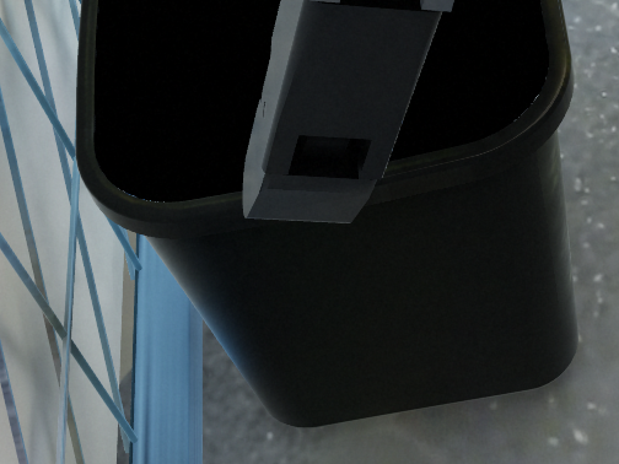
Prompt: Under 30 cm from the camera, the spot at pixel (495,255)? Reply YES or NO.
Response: NO

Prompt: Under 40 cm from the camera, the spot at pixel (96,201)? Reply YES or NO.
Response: NO

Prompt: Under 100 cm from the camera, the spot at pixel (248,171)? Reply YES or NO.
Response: YES

